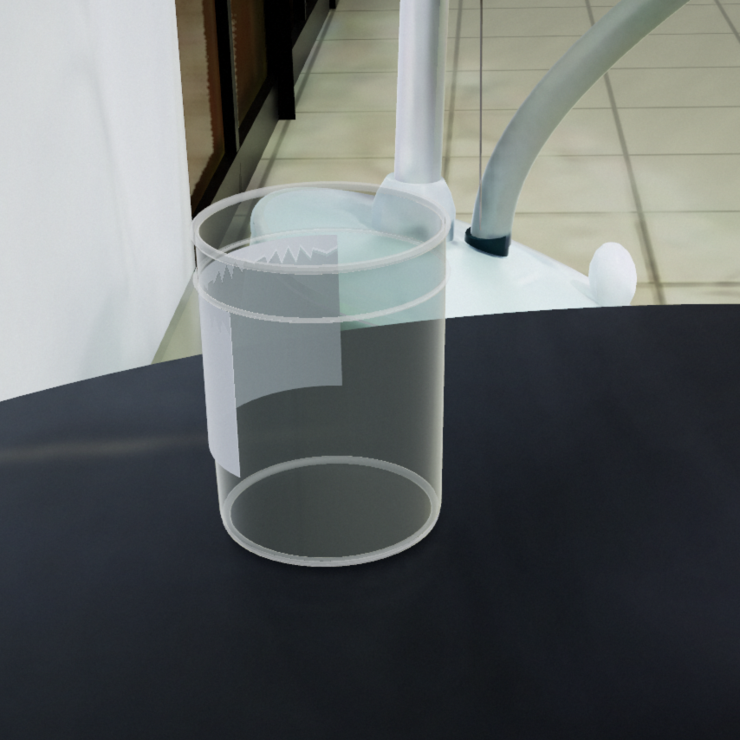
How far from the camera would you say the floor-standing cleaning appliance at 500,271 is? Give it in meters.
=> about 0.932 metres
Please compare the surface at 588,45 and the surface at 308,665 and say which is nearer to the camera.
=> the surface at 308,665
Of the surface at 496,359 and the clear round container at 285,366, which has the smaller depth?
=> the clear round container at 285,366
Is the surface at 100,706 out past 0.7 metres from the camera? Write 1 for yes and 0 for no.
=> 0
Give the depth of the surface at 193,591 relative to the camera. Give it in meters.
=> about 0.317 metres
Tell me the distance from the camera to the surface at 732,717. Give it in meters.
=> about 0.277 metres
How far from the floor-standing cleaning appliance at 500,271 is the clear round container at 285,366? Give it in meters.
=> about 0.637 metres
